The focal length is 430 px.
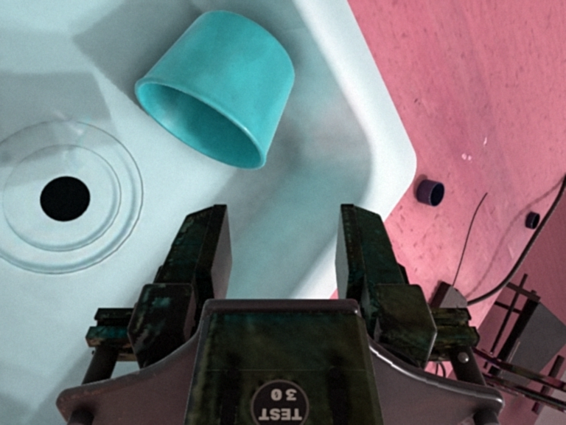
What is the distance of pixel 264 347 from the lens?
0.070 meters

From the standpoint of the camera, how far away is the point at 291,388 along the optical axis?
64mm

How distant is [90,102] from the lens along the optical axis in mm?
184

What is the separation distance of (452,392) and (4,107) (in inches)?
7.06

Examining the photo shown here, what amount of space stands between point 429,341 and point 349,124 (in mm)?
129

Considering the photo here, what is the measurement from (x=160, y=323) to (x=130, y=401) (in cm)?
1.7

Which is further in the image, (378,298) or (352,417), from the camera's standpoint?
(378,298)

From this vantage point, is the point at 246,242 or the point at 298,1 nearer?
the point at 298,1

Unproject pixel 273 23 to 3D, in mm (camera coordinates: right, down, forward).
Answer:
(-4, -79, 181)

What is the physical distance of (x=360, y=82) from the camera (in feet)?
0.629

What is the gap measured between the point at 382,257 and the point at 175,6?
14.9cm

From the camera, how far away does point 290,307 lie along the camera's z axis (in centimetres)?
7.7

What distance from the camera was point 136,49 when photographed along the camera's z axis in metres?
0.189

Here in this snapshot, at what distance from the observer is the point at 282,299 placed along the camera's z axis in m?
0.079

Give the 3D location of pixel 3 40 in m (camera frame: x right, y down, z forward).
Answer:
(-0.104, -0.064, 0.160)

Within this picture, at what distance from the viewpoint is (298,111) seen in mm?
226

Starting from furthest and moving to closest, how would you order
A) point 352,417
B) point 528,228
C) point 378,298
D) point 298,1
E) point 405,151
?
point 528,228 → point 405,151 → point 298,1 → point 378,298 → point 352,417
